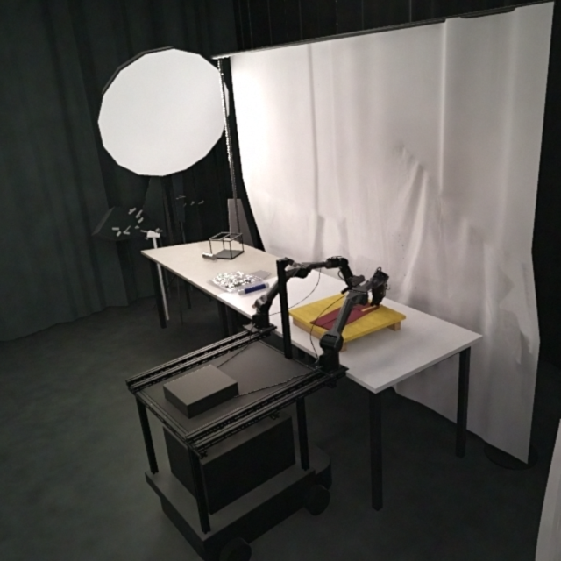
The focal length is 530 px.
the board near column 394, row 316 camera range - 2.81 metres
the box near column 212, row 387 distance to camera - 2.36 metres
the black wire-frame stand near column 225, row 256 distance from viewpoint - 4.26 metres
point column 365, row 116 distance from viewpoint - 3.14 metres
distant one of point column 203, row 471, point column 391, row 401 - Point column 391, row 401
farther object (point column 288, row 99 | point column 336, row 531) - Point column 288, row 99
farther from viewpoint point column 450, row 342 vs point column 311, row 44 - Point column 311, row 44
